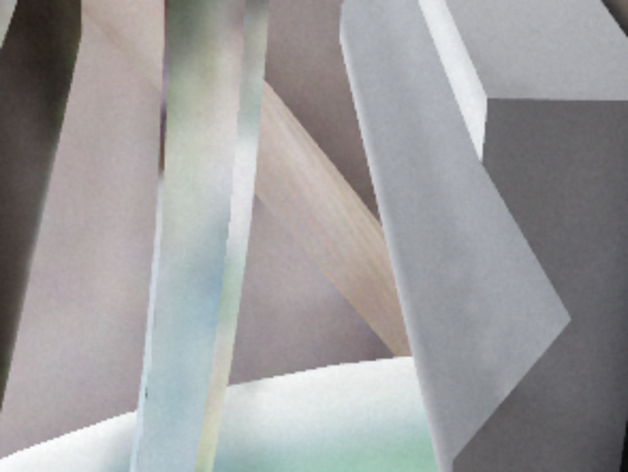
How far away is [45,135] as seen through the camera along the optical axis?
4.16 inches

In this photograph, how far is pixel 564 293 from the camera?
71mm

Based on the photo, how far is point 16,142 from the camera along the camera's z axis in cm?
9.9

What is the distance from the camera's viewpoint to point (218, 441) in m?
0.152

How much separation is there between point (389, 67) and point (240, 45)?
0.090ft

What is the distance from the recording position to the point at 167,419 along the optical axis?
0.475ft

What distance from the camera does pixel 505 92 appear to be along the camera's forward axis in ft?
0.221

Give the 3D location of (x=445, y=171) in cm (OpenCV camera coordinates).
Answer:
(0.7, -0.4, 9.4)

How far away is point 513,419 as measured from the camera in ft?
0.241

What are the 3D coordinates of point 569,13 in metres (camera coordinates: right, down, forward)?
(0.012, -0.010, 0.077)

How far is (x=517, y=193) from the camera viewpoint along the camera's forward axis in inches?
2.71

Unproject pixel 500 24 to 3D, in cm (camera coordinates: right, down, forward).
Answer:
(0.8, -1.0, 7.6)

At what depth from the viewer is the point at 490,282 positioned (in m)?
0.081
